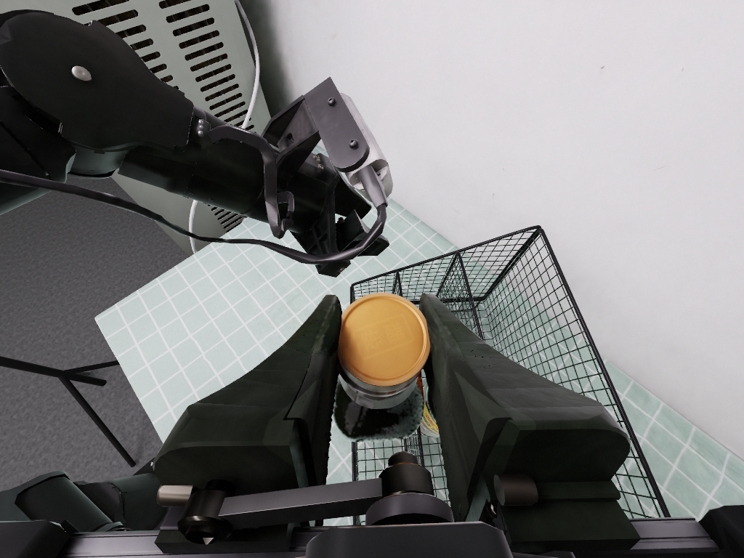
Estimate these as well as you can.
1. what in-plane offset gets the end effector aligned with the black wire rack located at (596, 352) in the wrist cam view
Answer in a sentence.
Aiming the tool tip at the black wire rack located at (596, 352) without moving forward requires 0.201m to the right and 0.116m down.
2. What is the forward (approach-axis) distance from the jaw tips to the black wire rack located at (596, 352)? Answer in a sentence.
The remaining forward travel before the fingers are even with the black wire rack located at (596, 352) is 0.095m.
